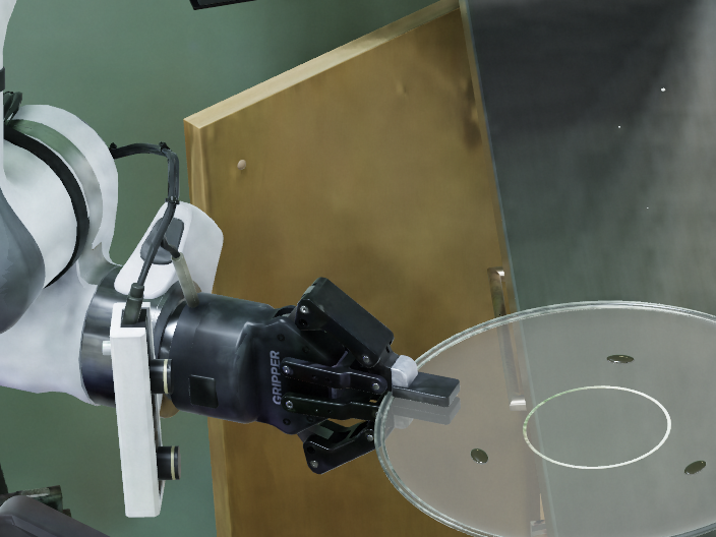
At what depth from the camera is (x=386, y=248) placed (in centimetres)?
347.0

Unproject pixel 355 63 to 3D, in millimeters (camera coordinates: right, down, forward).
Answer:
(-2, -150, 3367)

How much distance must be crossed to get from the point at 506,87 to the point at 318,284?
0.496 metres

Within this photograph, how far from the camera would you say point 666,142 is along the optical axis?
315.9cm

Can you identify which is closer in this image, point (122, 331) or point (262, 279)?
point (122, 331)

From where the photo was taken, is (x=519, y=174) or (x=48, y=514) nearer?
(x=48, y=514)

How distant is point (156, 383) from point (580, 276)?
39.2 cm

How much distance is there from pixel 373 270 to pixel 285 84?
0.662 feet

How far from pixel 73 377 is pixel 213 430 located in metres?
0.625

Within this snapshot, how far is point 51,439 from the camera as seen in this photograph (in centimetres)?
369.0

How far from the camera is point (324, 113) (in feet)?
11.044

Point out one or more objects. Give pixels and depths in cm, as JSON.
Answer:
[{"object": "glass turntable", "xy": [632, 468], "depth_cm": 269.7}]

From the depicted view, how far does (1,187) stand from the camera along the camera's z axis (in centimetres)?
271.9

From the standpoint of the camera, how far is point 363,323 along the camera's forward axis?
109.02 inches

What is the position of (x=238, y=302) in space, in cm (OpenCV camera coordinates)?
(-7.3, 2.1, 281.0)

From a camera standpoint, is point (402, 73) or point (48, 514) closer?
point (48, 514)

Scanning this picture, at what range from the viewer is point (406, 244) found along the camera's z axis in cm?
348.2

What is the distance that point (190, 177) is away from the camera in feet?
10.901
